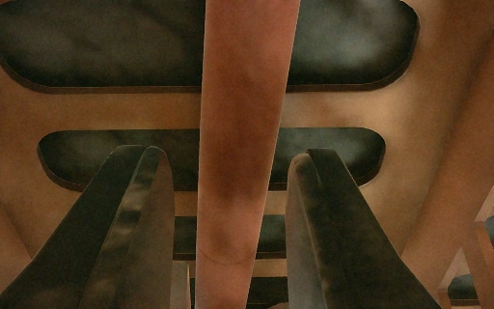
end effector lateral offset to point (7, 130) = Left 36 millimeters.
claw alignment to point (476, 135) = Right 36 millimeters, then up 12 millimeters.
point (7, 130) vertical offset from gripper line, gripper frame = Up 9 millimeters.
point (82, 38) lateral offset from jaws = Left 22 millimeters.
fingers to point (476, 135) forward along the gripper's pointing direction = 7 millimeters.
